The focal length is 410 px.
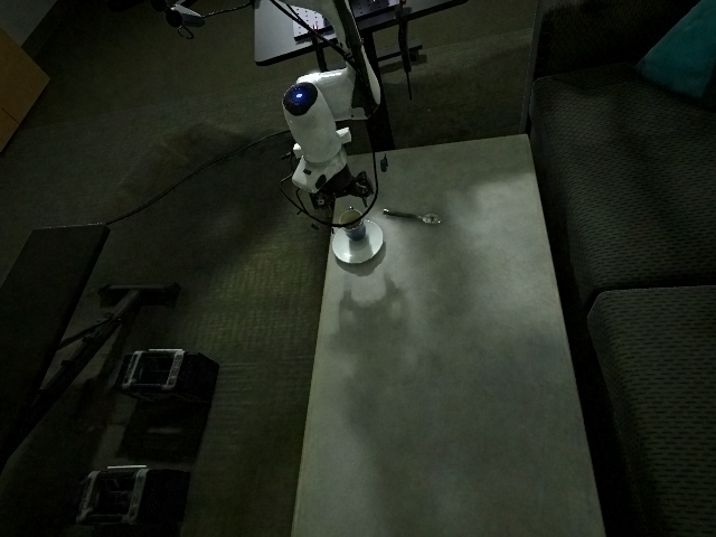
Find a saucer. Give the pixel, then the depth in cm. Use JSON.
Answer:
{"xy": [367, 252], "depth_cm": 107.7}

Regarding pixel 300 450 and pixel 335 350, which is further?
pixel 300 450

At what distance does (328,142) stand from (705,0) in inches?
41.67

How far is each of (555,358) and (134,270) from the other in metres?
1.774

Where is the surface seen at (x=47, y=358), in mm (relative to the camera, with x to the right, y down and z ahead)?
(-915, 265, 1206)

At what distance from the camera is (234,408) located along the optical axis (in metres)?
1.421

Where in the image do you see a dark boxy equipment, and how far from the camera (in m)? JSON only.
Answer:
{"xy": [149, 488], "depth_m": 1.194}

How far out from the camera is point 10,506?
1427 millimetres

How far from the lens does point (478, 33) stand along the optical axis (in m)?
2.195

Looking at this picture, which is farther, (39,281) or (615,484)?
(39,281)

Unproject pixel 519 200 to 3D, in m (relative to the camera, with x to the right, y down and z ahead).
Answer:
(0.420, -0.176, 1.062)

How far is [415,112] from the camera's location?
1.987 meters

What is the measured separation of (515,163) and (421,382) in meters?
0.657

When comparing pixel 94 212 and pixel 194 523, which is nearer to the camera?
pixel 194 523

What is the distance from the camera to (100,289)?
5.897ft

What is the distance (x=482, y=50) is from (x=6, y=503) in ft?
9.150

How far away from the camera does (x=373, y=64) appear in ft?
4.078

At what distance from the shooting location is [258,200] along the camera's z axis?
192.3 cm

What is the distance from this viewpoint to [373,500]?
0.788 m
